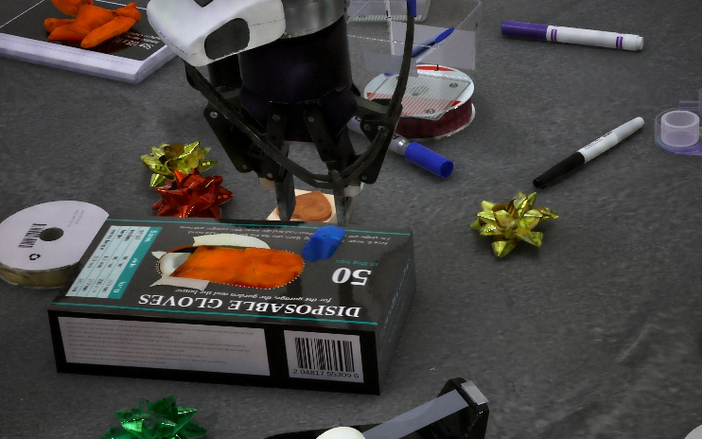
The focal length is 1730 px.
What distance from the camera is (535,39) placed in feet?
5.49

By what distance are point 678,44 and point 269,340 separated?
2.040ft

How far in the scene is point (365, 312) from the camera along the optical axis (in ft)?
3.92

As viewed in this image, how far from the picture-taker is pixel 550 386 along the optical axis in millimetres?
1200

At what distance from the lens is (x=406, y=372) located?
1228 millimetres

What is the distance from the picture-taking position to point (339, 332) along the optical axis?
3.886ft

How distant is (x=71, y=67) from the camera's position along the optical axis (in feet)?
5.54

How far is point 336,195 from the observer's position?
1.22 meters

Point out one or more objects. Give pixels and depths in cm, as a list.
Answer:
- gold bow (521, 219): 134.6 cm
- orange glove (90, 30): 171.7 cm
- dark box (174, 318): 121.0 cm
- clear purple tape roll (691, 127): 145.9 cm
- red bow (206, 202): 141.0 cm

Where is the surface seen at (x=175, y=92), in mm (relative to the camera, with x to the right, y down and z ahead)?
(-166, -120, 1636)

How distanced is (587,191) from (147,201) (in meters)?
0.37

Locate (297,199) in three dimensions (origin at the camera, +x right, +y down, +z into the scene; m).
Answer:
(-0.043, -0.016, 1.401)

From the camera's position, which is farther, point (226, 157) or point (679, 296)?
point (226, 157)

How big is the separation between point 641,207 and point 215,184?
0.35 meters

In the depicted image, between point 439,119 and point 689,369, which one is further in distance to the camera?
point 439,119

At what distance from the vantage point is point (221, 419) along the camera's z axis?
1199mm

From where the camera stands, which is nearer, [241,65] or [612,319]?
[241,65]

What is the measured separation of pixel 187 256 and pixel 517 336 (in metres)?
0.25
